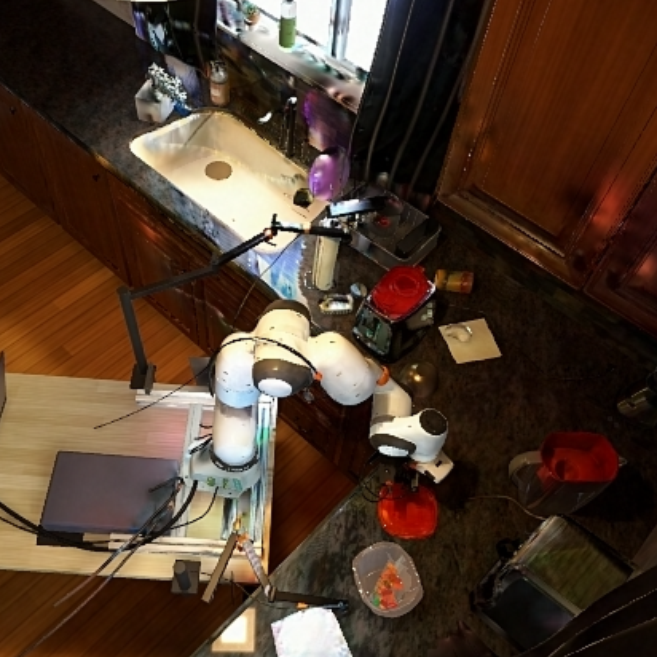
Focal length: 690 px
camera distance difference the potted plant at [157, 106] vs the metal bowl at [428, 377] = 0.6 m
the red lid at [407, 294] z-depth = 2.0 m
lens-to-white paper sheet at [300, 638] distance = 1.6 m
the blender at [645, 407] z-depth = 2.0 m
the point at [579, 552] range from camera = 1.5 m
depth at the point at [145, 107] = 2.6 m
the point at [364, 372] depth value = 1.4 m
